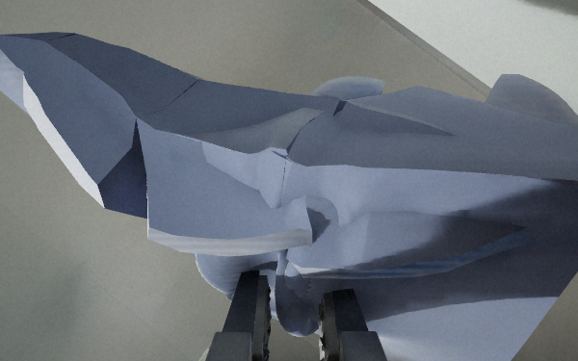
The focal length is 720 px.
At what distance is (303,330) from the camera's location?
0.177 m

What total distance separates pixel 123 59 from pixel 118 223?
41.9cm

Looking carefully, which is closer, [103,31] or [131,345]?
[131,345]

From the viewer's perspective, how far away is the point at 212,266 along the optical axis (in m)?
0.174

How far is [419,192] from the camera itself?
14.8 centimetres

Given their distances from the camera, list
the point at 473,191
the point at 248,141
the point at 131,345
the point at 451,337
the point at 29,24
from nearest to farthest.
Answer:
the point at 473,191 < the point at 248,141 < the point at 451,337 < the point at 131,345 < the point at 29,24

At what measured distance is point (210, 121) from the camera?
0.180 m

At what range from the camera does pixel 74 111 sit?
7.45 inches

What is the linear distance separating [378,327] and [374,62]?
0.504 meters

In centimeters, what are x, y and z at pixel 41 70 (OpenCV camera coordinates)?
(-6.9, -3.1, 20.0)

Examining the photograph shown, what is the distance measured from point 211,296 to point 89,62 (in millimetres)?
418

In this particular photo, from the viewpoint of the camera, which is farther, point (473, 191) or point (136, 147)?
point (136, 147)

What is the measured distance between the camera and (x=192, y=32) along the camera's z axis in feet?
2.144

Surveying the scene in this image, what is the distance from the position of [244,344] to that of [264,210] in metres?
0.034

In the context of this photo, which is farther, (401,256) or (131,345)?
(131,345)

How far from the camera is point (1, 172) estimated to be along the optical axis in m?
0.601

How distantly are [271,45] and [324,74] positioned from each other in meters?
0.055

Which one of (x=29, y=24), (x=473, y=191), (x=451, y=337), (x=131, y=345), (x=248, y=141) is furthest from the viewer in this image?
(x=29, y=24)

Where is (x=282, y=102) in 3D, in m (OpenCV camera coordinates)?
(-0.002, -0.020, 0.182)

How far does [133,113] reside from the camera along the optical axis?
0.178 meters

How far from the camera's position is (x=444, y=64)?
2.204 ft

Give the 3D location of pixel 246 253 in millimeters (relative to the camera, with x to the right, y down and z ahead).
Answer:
(-10, 17, 164)

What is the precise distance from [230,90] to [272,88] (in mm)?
464
